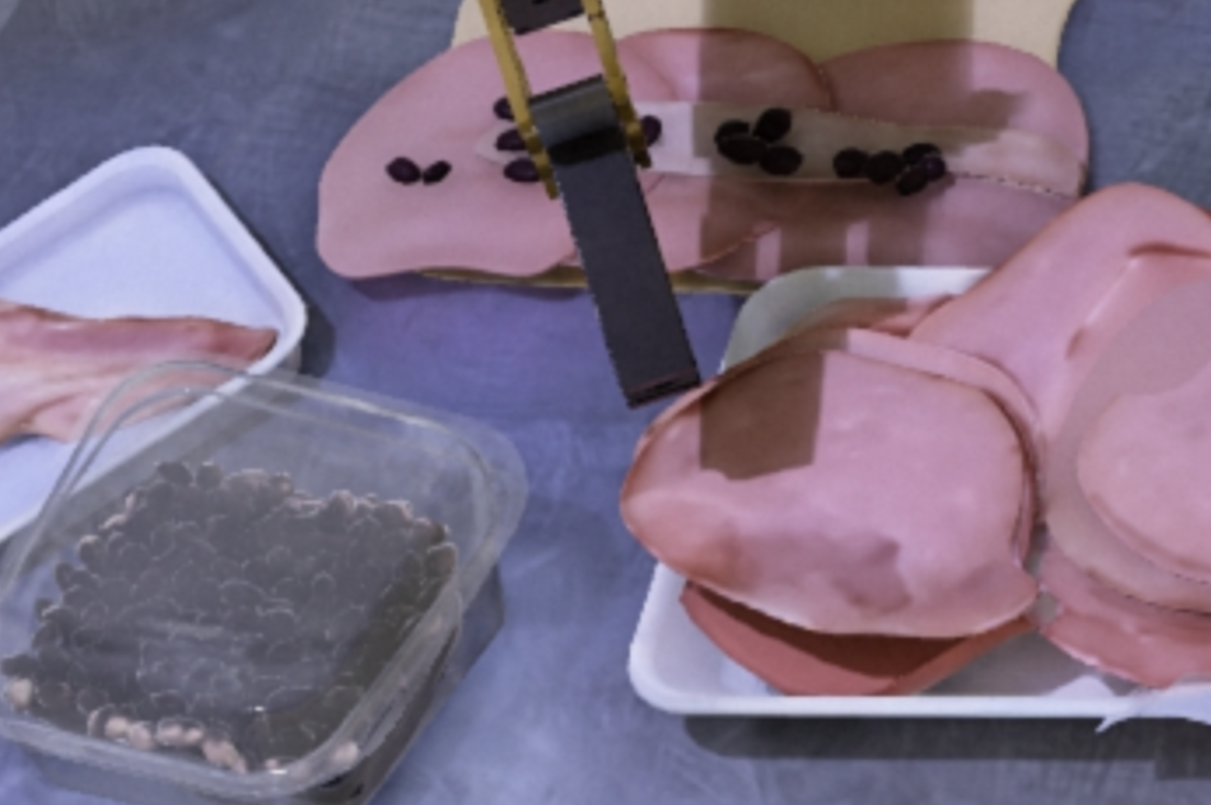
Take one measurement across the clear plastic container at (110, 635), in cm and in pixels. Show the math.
Actual size: about 13.9 cm
Opposite edges: (14, 537), (478, 657)
Size in pixels = sqrt((478 - 14)^2 + (657 - 537)^2) = 479 px
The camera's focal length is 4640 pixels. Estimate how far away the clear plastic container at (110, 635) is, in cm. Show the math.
Distance = focal length * actual size / size in pixels = 4640 * 13.9 / 479 = 134.6 cm
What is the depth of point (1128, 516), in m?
1.276
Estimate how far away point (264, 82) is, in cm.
155.2
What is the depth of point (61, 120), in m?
1.571
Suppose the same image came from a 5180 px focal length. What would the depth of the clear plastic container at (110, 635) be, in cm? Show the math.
Distance = focal length * actual size / size in pixels = 5180 * 13.9 / 479 = 150.3 cm
